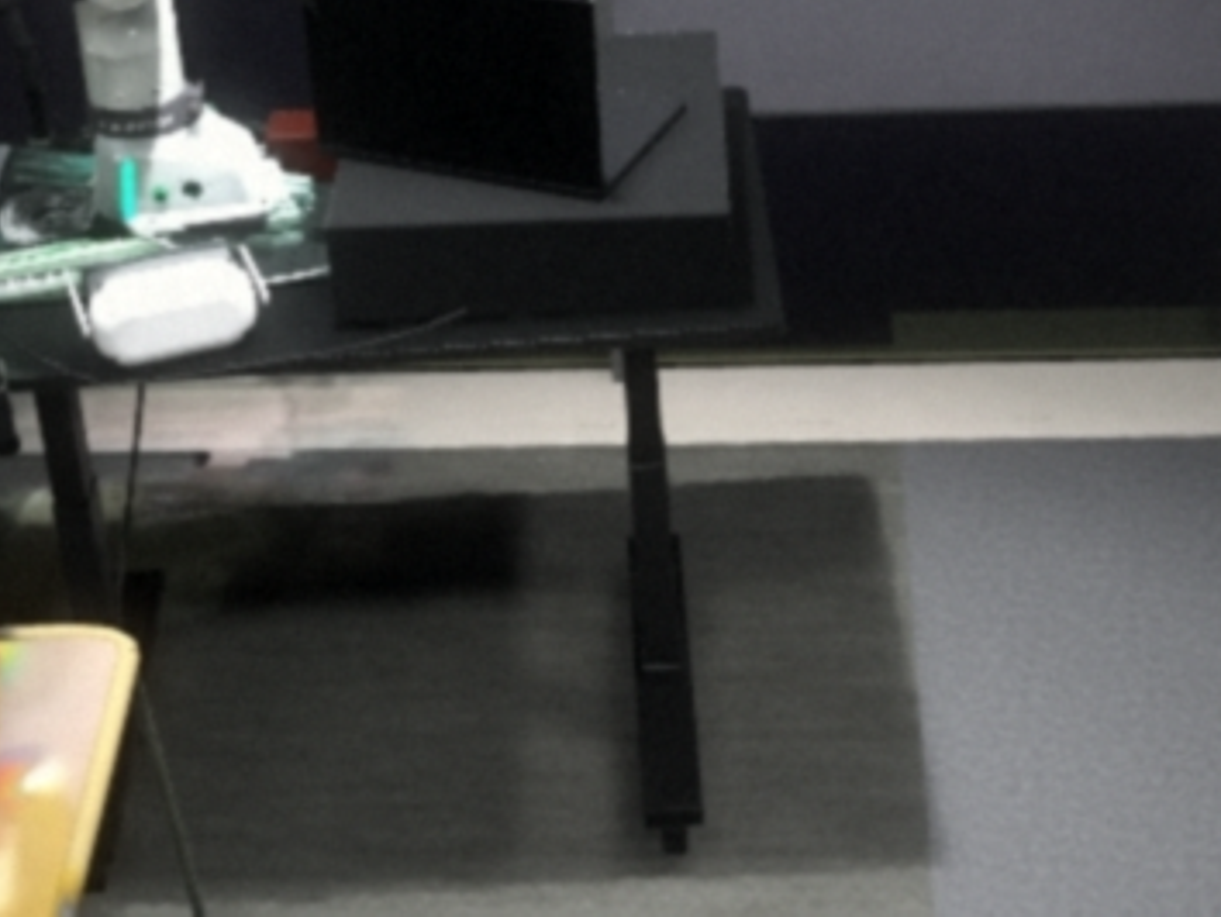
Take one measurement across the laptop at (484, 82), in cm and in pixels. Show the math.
True size: about 43.4 cm
Endpoints: (307, 53), (682, 116)
Size in the image = sqrt((682 - 307)^2 + (116 - 53)^2) = 380 px
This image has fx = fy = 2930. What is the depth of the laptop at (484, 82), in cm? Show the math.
Distance from the camera = focal length * true size / size in the image = 2930 * 43.4 / 380 = 334.6 cm
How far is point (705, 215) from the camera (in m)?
3.161
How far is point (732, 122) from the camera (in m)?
3.621
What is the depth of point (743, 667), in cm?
388.4
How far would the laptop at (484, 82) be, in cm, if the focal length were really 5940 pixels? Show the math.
Distance from the camera = focal length * true size / size in the image = 5940 * 43.4 / 380 = 678.4 cm
